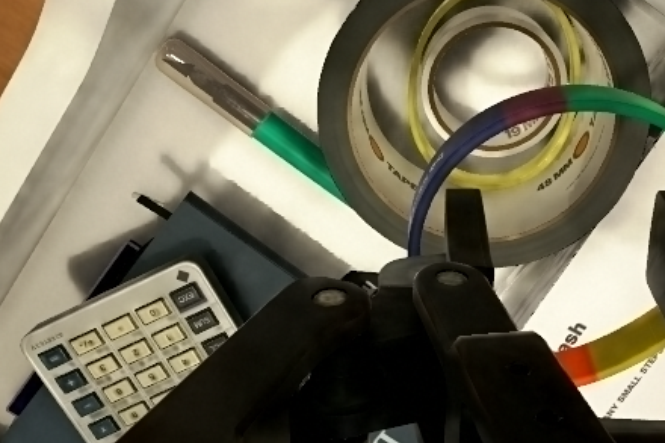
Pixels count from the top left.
Project the fingertip-to-tape roll at (555, 62) vector onto the approach axis: how long is it? (in centimetres) No need to be exact. Answer in a sentence.
The approach depth from the fingertips to the tape roll at (555, 62) is about 10 centimetres.

Sideways distance, fingertips to the yellow wristband at (473, 179)? (in centimetres) No need to be exact. Answer in a sentence.
The lateral offset of the yellow wristband at (473, 179) from the gripper fingertips is 1 centimetre left.

Find how much the tape roll at (555, 62) is above or below the end effector axis, per the wrist camera. (in centimetres) No need to be exact. Answer in a sentence.
From the hand camera's perspective, the tape roll at (555, 62) is offset from the gripper centerline by 1 centimetre up.

